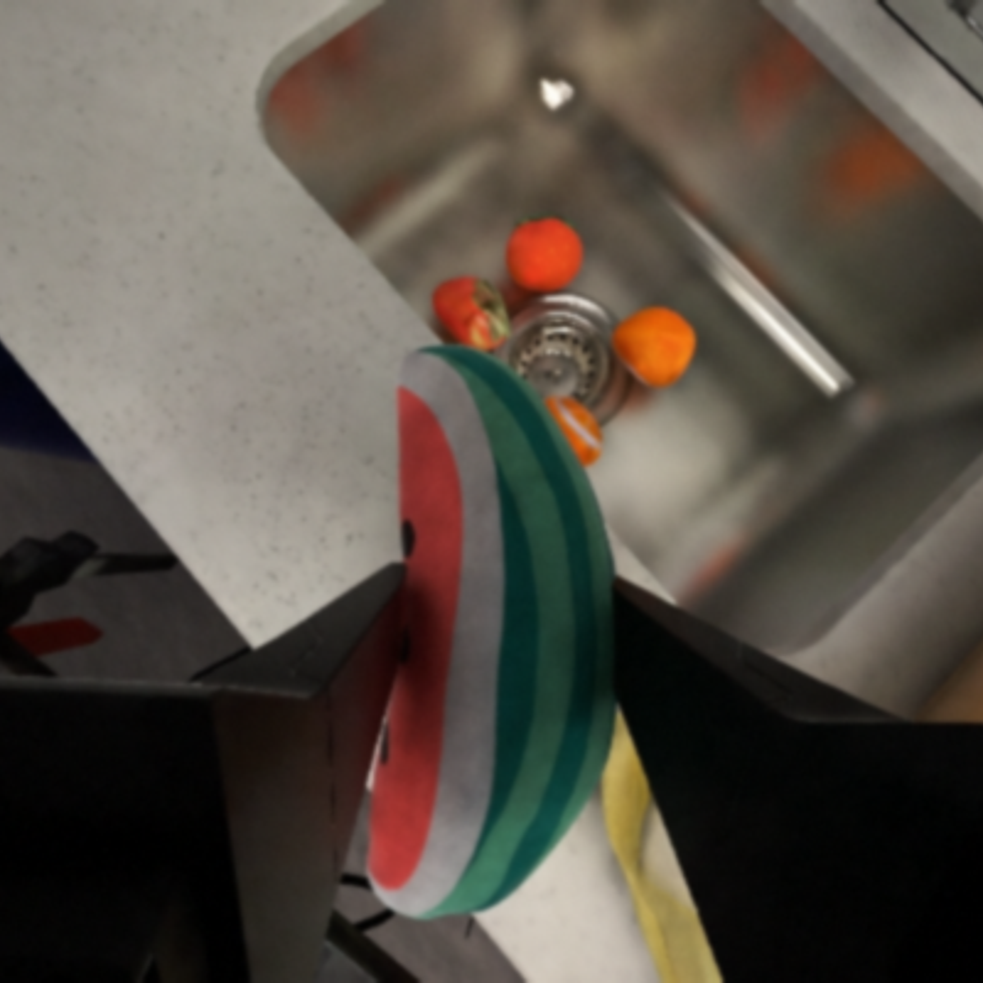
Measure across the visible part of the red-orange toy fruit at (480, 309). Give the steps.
Real size ≈ 4.7 cm
Endpoints: (445, 327), (501, 299)
Size in pixels = √((501 - 445)² + (327 - 299)²) = 63 px
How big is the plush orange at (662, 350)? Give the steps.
Real size ≈ 5.4 cm
Endpoints: (629, 317), (682, 370)
Size in pixels = √((682 - 629)² + (370 - 317)²) = 75 px
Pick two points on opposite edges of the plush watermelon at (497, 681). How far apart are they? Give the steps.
Real size ≈ 10.9 cm
Endpoints: (483, 911), (516, 373)
Size in pixels = √((516 - 483)² + (911 - 373)²) = 539 px
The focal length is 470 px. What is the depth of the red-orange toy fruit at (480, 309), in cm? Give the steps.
Distance from the camera = focal length · real size / size in pixels = 470 · 4.7 / 63 = 35.1 cm
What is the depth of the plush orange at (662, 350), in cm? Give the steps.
Distance from the camera = focal length · real size / size in pixels = 470 · 5.4 / 75 = 33.8 cm
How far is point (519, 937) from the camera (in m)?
0.188
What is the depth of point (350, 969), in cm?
22.8
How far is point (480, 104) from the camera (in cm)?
36.9
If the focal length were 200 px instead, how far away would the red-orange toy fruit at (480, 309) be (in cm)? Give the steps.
Distance from the camera = focal length · real size / size in pixels = 200 · 4.7 / 63 = 14.9 cm
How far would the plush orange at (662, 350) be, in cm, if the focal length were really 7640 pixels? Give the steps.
Distance from the camera = focal length · real size / size in pixels = 7640 · 5.4 / 75 = 550.1 cm
